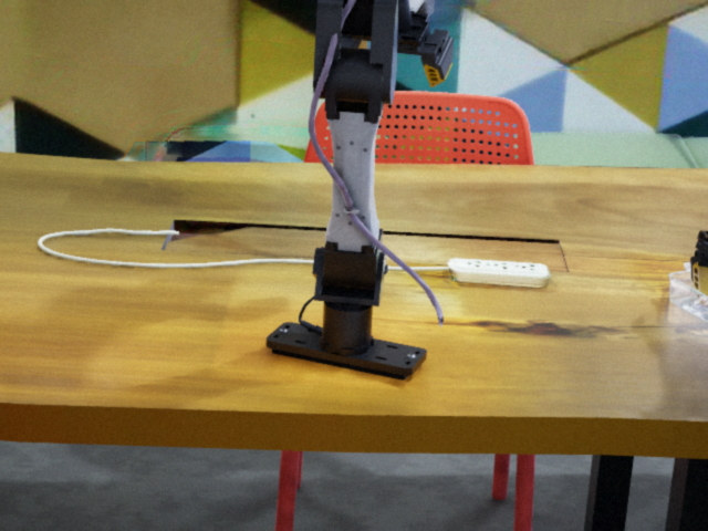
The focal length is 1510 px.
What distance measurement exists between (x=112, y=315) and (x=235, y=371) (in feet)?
0.783

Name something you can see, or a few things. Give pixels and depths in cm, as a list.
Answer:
- red chair (510, 108): 281.2 cm
- white power strip (496, 268): 221.2 cm

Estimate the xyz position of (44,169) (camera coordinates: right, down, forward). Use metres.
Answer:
(-0.538, -0.167, 2.624)

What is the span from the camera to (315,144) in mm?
1770

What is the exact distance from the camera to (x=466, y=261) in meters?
2.232

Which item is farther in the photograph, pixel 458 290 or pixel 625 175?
pixel 625 175

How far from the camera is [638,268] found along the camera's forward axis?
2.300 m

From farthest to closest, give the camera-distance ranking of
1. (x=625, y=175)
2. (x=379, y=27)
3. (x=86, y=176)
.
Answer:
(x=625, y=175) > (x=86, y=176) > (x=379, y=27)

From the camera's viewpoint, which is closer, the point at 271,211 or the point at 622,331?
the point at 622,331

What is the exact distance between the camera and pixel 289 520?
2.603 m

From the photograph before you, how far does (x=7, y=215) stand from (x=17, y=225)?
52mm

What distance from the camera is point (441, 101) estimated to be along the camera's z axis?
283.2 centimetres

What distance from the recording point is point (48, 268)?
2.178m

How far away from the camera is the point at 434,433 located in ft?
5.882

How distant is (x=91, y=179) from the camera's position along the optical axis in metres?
2.583

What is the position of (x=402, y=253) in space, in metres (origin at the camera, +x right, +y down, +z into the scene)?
(0.074, -0.018, 2.309)

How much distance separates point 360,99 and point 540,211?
85.4cm

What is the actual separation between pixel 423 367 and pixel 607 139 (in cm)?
220.3
